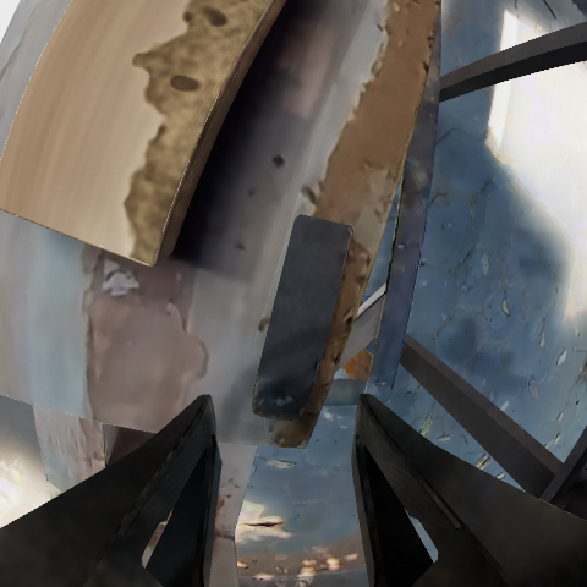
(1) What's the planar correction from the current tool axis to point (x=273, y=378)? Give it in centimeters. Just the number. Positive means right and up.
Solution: [-0.4, -1.4]
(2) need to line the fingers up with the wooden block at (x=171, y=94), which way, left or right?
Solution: left
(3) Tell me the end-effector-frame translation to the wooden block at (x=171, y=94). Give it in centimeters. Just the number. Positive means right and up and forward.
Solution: [-2.7, 8.8, 1.6]
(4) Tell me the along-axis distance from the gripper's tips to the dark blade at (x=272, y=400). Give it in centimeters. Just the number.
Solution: 3.3
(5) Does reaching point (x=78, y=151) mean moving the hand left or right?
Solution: left
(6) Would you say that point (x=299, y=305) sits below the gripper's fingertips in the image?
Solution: no
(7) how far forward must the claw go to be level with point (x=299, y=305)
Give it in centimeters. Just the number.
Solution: 4.1
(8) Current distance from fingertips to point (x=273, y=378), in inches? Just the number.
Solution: 1.5
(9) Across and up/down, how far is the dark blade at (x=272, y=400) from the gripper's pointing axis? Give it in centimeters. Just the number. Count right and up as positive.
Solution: [-0.5, -2.5]
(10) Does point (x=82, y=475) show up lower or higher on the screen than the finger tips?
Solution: lower
